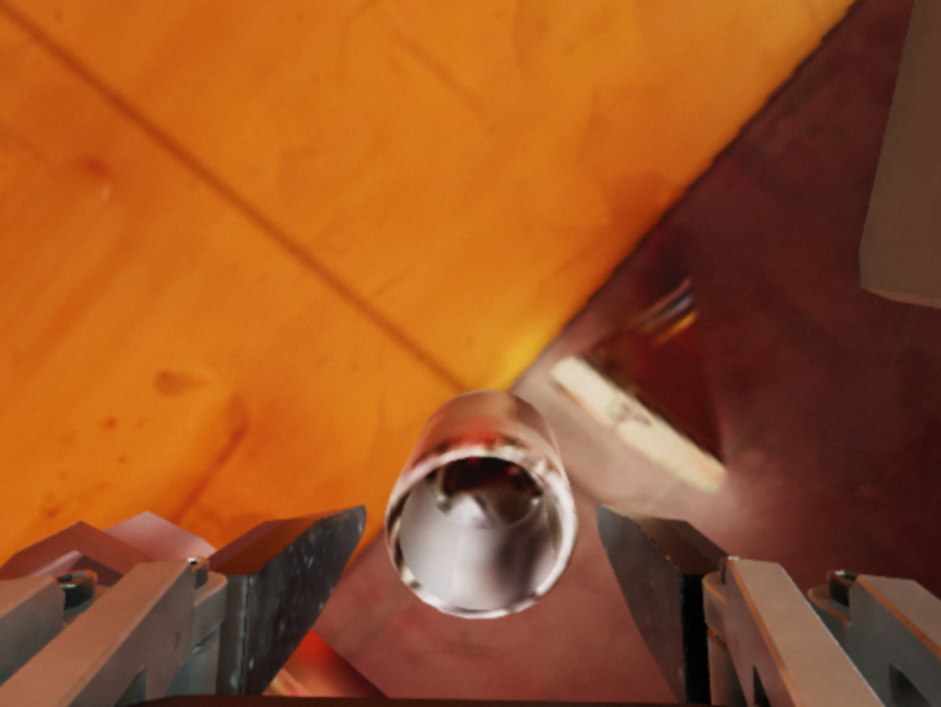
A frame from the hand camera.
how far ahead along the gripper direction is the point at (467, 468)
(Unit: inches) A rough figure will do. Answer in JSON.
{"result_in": 1}
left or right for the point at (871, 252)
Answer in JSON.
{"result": "right"}
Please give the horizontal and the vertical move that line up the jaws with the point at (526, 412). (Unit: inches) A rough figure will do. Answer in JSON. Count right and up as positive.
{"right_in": 1, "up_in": 1}
